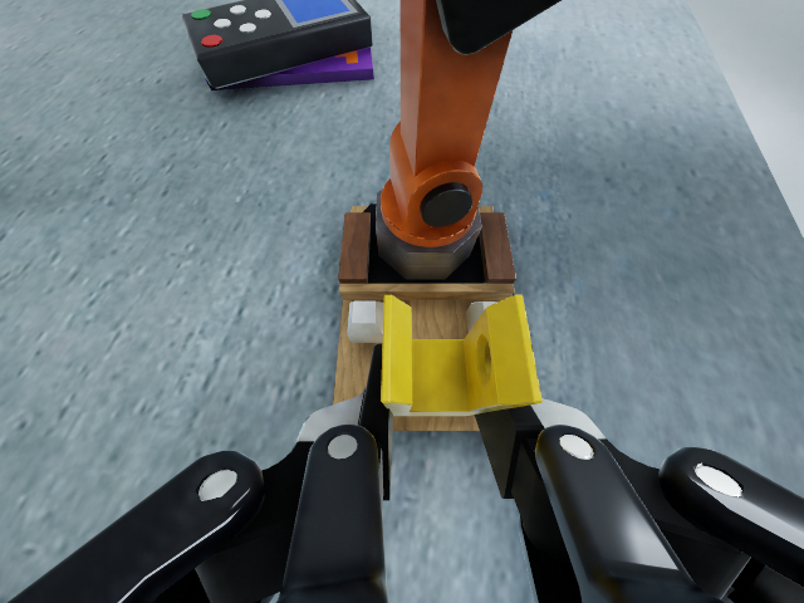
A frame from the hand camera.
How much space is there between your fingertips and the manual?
21.0 centimeters.
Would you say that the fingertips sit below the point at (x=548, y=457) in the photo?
No.
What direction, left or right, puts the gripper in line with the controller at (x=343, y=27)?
Left.
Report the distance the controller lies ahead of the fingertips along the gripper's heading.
15.6 centimeters.
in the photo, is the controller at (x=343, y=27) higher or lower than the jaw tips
Higher.
